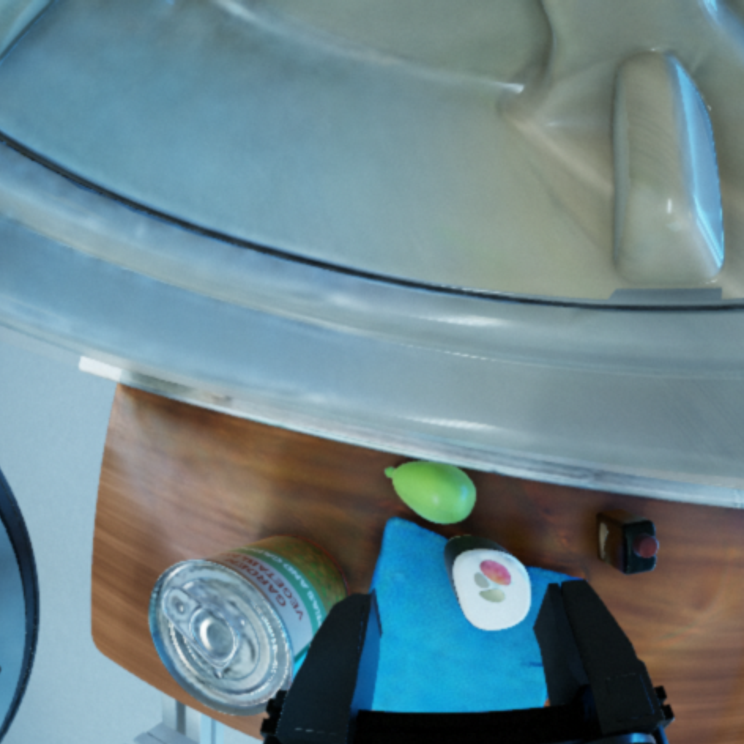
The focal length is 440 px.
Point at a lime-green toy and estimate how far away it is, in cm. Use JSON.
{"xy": [426, 495], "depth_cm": 18.1}
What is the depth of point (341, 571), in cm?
20.5
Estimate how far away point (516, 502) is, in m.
0.21
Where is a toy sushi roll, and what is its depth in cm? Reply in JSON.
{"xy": [497, 574], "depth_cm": 16.5}
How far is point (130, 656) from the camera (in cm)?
20.2
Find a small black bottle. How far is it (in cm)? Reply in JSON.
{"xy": [612, 541], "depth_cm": 17.5}
